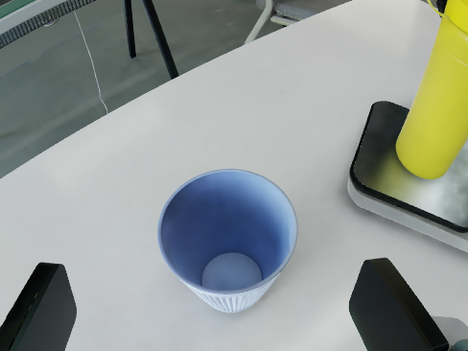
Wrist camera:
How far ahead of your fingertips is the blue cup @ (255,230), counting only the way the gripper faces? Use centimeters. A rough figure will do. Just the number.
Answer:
13
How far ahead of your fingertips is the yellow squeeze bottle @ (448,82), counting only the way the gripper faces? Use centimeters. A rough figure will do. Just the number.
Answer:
11
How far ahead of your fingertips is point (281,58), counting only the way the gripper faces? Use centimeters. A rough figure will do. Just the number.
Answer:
41
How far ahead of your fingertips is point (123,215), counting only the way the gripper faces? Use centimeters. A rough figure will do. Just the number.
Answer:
20
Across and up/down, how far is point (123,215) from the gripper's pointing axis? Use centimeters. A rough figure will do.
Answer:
left 8, down 10
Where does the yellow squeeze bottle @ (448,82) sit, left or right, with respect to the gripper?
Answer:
right
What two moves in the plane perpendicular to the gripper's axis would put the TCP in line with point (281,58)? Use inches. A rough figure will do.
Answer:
right 5, up 2
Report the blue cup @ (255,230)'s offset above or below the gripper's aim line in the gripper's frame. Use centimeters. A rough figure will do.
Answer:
down 7
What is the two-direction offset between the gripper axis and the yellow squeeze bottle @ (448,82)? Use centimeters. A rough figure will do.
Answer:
right 18, up 6
